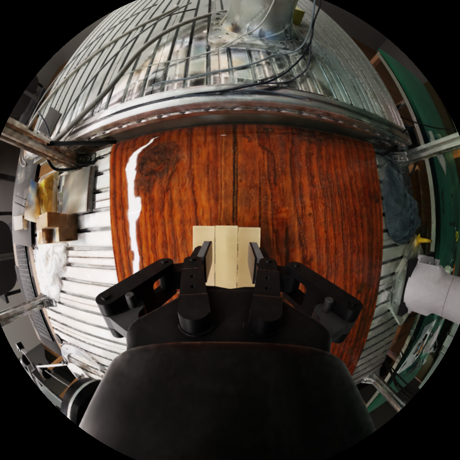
(1) The dark grey cloth located at 408,219: still ahead of the fingertips after they advance 50 mm in the direction they face? Return a boolean.
Solution: true
(2) Project the fingertip-to-grey hose located at 115,81 vector onto the approach axis: how long is it (mm)?
Solution: 104
(3) Where does the grey rectangular slab located at 76,188 sit relative to the end effector, in its frame, along all three axes (mm)? Count right and down and forward as positive.
Solution: [-341, -79, +134]
(4) Gripper aimed at the spot at pixel 207,181, within 50 mm? Return a boolean.
Solution: false
